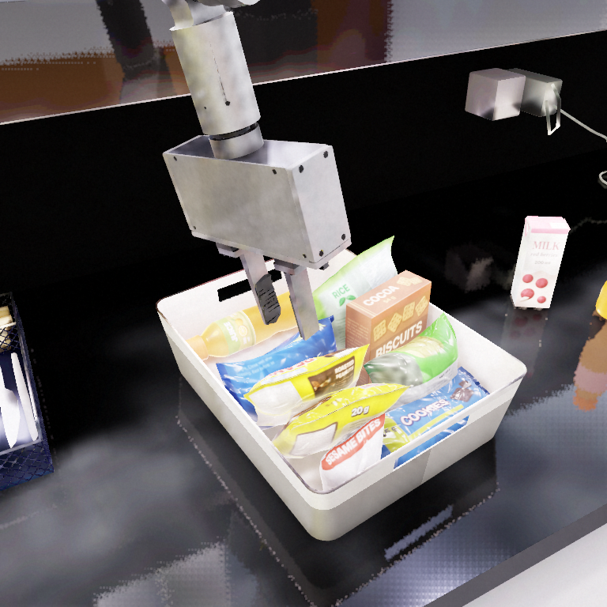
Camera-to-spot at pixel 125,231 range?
36 inches

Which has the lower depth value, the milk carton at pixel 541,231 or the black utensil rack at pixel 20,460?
the black utensil rack

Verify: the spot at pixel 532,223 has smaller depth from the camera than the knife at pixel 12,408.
no

